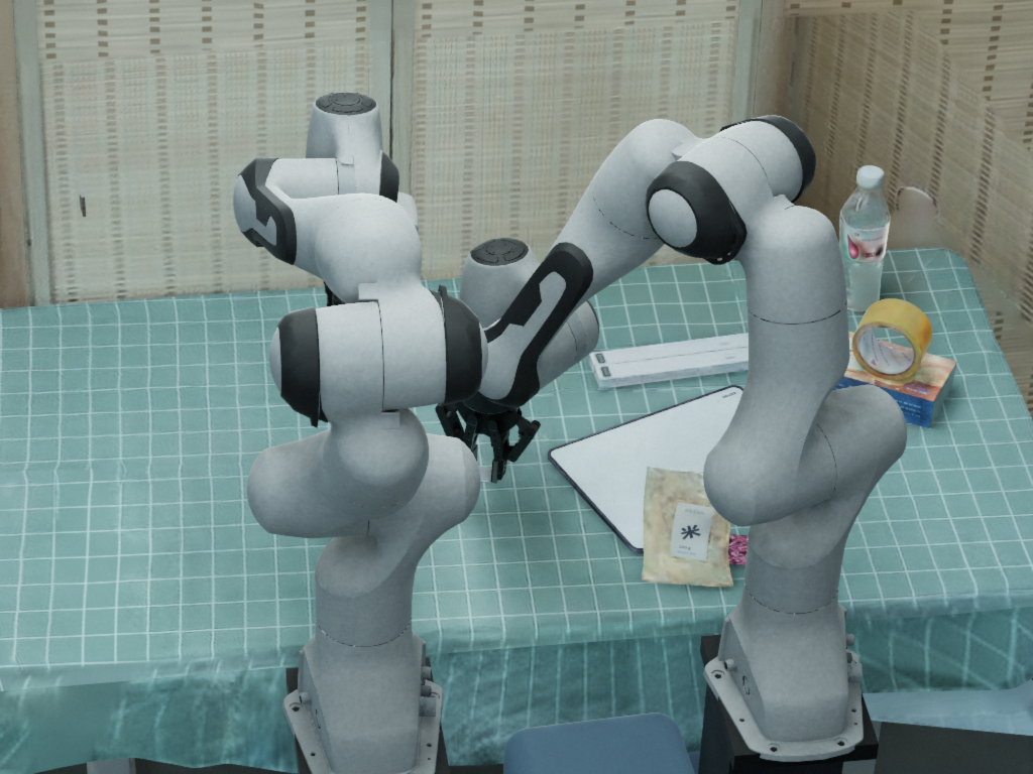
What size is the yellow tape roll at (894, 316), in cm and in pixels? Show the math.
Physical span ≈ 10.8 cm
Edge pixels: (873, 375), (910, 303)
Span in the image = √((910 − 873)² + (375 − 303)²) = 81 px
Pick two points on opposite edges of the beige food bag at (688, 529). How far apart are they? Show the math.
Physical span ≈ 14.3 cm
Edge pixels: (687, 584), (690, 470)
Span in the image = √((690 − 687)² + (584 − 470)²) = 114 px
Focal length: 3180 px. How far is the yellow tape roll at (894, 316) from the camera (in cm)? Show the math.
Depth = focal length × physical span ÷ span in the image = 3180 × 10.8 ÷ 81 = 424.0 cm
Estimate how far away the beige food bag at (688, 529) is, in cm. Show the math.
Depth = focal length × physical span ÷ span in the image = 3180 × 14.3 ÷ 114 = 398.9 cm
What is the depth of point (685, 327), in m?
4.336
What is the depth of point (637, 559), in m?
3.960
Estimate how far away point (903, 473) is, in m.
4.108
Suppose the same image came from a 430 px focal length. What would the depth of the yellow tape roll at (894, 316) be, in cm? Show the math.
Depth = focal length × physical span ÷ span in the image = 430 × 10.8 ÷ 81 = 57.3 cm
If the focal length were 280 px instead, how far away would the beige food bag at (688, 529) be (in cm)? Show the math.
Depth = focal length × physical span ÷ span in the image = 280 × 14.3 ÷ 114 = 35.1 cm
